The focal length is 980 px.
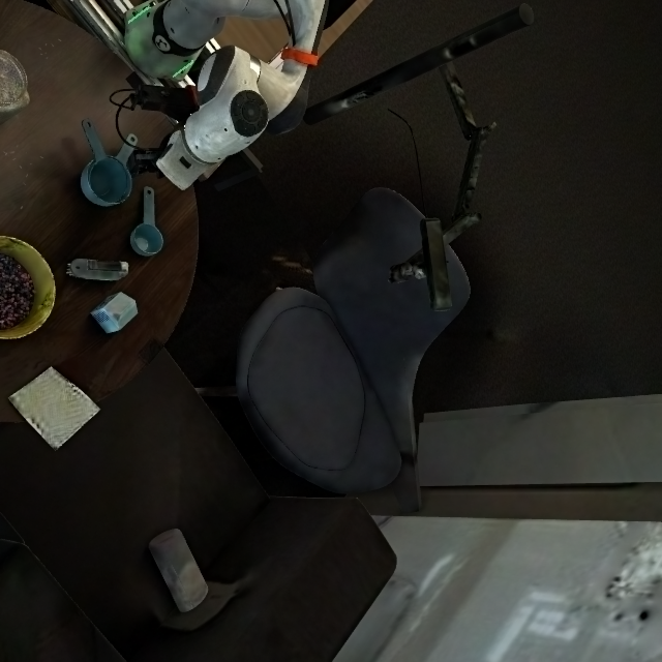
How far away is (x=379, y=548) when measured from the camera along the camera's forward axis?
2.58m

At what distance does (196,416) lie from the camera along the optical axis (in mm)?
2714

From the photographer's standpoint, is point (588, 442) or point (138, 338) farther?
point (588, 442)

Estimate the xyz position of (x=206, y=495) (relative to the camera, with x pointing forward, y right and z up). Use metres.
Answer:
(2.703, -0.345, -0.456)

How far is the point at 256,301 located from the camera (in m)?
3.35

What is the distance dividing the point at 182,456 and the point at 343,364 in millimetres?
571

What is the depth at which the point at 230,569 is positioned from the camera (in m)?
2.61

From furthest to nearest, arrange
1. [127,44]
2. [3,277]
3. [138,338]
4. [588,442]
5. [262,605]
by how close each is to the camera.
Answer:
[588,442]
[262,605]
[127,44]
[138,338]
[3,277]

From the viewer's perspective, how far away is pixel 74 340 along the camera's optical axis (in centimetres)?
176.5

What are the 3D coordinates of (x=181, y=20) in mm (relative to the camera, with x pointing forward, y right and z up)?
(1994, -305, 634)

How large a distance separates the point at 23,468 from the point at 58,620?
498 mm

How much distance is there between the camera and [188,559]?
2543mm

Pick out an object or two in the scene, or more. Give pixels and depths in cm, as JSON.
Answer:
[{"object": "chair", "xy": [343, 367], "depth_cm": 293.4}, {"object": "yellow bowl", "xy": [30, 323], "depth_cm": 167.2}, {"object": "blue scoop", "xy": [112, 177], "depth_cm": 182.8}, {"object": "small teal measuring cup", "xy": [142, 238], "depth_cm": 187.3}, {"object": "white napkin", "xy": [51, 409], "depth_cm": 171.9}, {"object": "pale blue box", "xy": [117, 310], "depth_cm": 174.6}]

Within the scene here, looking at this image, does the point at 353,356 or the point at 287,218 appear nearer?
the point at 353,356

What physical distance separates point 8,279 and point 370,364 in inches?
58.02

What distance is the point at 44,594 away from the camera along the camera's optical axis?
2.00m

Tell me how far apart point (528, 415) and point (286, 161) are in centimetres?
124.1

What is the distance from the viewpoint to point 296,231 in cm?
350.9
